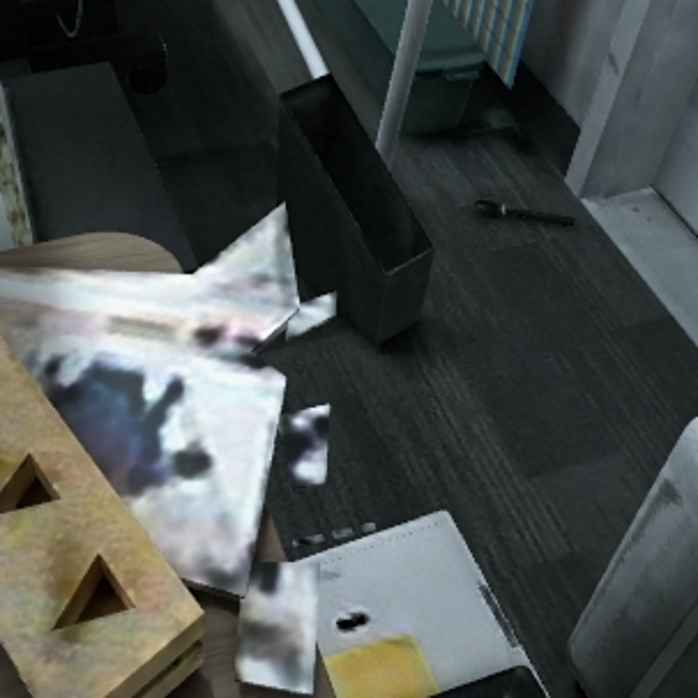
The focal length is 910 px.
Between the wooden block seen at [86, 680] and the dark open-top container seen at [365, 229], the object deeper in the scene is the dark open-top container.
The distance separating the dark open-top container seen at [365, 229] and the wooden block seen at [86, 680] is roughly 114.9 centimeters.
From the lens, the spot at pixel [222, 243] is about 145.6 centimeters away.
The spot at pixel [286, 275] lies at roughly 43.4 centimeters from the camera.
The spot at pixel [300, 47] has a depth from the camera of 178.2 centimeters.
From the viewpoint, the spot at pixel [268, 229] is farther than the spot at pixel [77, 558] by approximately 15.8 centimeters.
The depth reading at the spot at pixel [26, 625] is 28.1 centimeters.
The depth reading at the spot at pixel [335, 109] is 129.1 centimeters.
